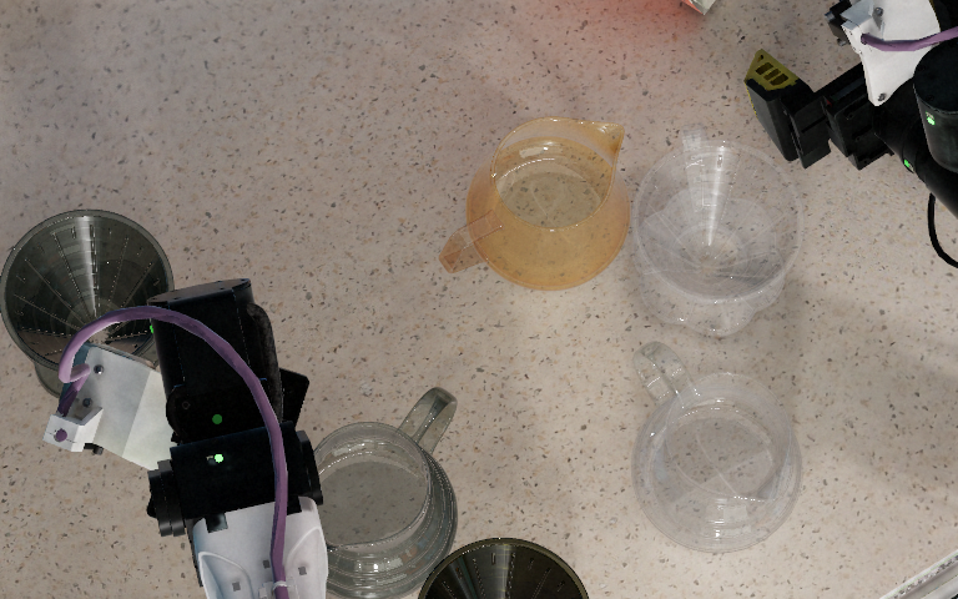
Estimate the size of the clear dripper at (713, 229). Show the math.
True size ~ 12.5 cm
Endpoints: (669, 323), (753, 147)
Apparent size = sqrt((753 - 669)**2 + (323 - 147)**2) = 195 px
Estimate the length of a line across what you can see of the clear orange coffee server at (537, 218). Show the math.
True size ~ 11.0 cm
Endpoints: (524, 288), (558, 117)
Apparent size = sqrt((558 - 524)**2 + (288 - 117)**2) = 174 px
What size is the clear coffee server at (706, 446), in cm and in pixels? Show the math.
True size ~ 10.1 cm
Endpoints: (633, 446), (799, 448)
Apparent size = sqrt((799 - 633)**2 + (448 - 446)**2) = 166 px
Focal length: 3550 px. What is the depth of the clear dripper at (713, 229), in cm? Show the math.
Distance from the camera = focal length * true size / apparent size = 3550 * 12.5 / 195 = 227.6 cm
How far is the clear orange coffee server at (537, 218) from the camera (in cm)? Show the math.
Distance from the camera = focal length * true size / apparent size = 3550 * 11.0 / 174 = 224.4 cm
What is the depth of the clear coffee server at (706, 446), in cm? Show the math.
Distance from the camera = focal length * true size / apparent size = 3550 * 10.1 / 166 = 216.0 cm
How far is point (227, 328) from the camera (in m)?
1.859
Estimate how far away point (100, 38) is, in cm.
228.7
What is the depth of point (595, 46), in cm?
229.1
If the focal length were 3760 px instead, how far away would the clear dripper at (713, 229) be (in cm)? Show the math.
Distance from the camera = focal length * true size / apparent size = 3760 * 12.5 / 195 = 241.0 cm
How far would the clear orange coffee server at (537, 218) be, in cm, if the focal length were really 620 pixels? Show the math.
Distance from the camera = focal length * true size / apparent size = 620 * 11.0 / 174 = 39.2 cm
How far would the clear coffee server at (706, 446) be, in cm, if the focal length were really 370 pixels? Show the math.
Distance from the camera = focal length * true size / apparent size = 370 * 10.1 / 166 = 22.5 cm
